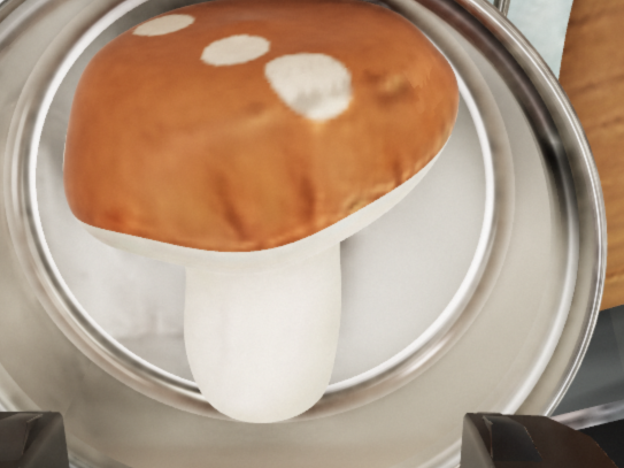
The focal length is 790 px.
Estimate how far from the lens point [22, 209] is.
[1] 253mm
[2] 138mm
[2] 138mm

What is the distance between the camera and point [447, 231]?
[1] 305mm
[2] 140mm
[2] 140mm

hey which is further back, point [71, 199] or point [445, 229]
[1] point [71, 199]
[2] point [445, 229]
[2] point [445, 229]

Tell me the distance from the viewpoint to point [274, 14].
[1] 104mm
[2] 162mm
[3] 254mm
[1] 104mm

